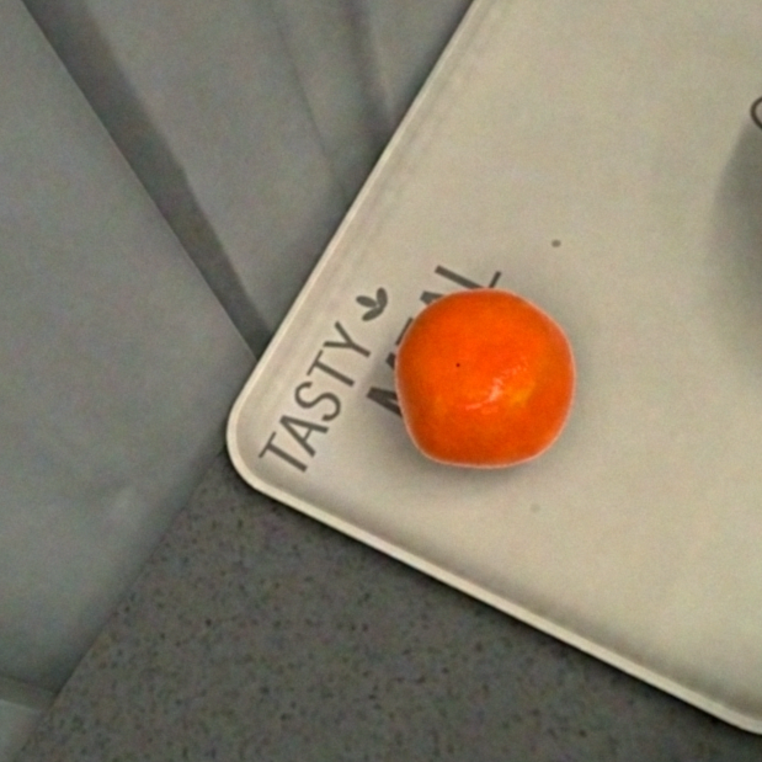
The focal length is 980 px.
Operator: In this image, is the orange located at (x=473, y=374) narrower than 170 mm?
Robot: Yes.
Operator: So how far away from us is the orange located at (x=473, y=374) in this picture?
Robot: 378 mm.
